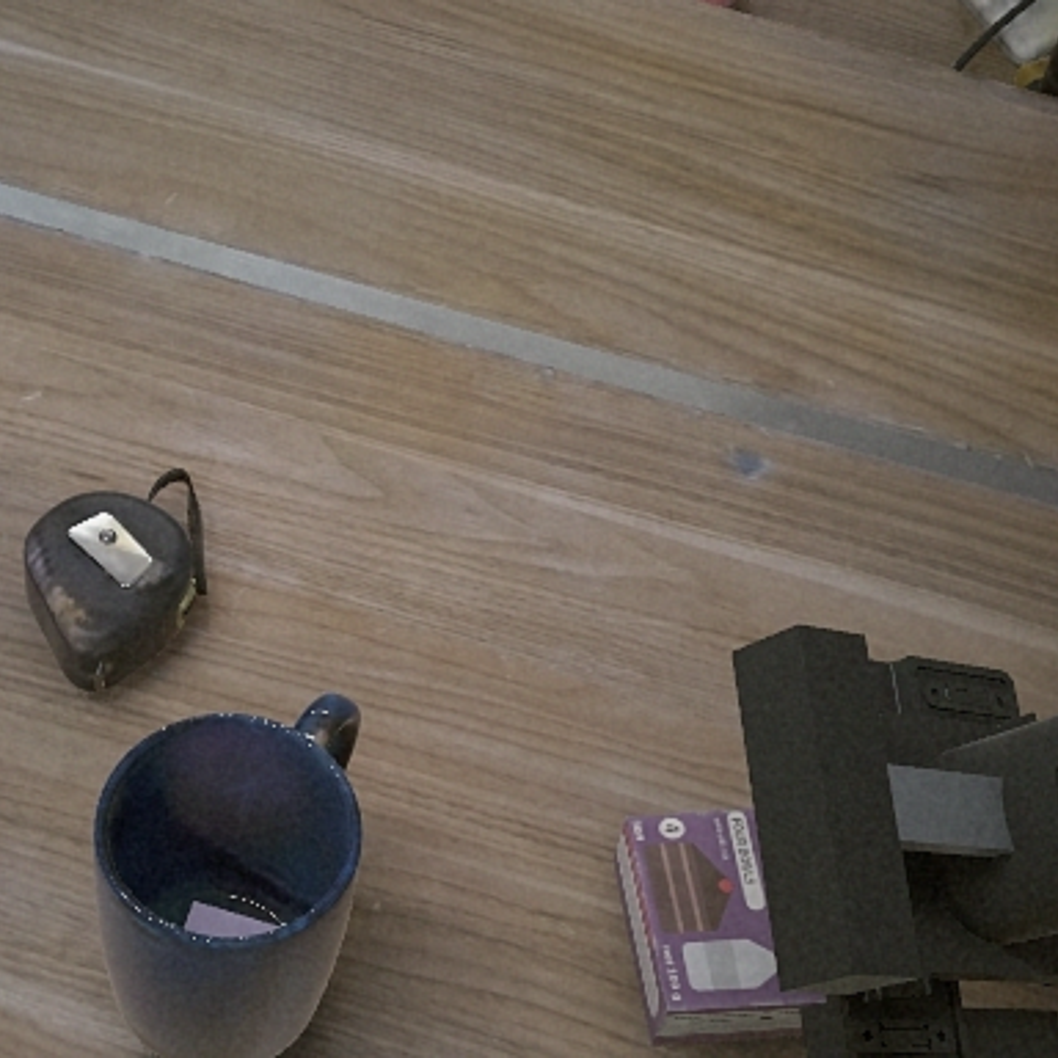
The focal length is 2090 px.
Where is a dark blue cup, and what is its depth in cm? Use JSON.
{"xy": [213, 836], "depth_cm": 71.2}
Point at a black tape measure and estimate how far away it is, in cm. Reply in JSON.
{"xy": [86, 610], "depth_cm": 76.5}
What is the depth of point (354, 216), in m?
0.956
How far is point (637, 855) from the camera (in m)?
0.727
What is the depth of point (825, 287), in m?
0.956
